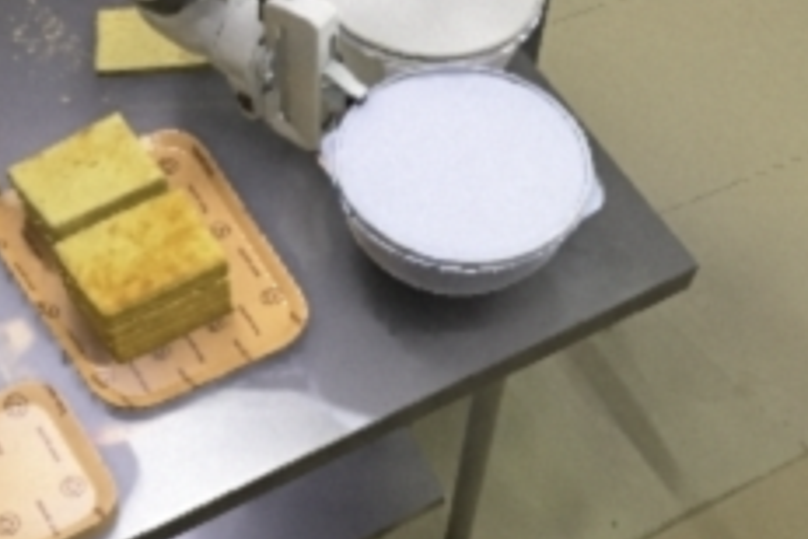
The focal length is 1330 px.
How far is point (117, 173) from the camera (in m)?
1.393
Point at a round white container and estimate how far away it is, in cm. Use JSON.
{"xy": [484, 1], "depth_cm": 151.2}
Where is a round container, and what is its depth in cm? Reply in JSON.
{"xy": [505, 148], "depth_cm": 136.1}
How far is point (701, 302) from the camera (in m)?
2.416
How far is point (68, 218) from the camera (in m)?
1.355
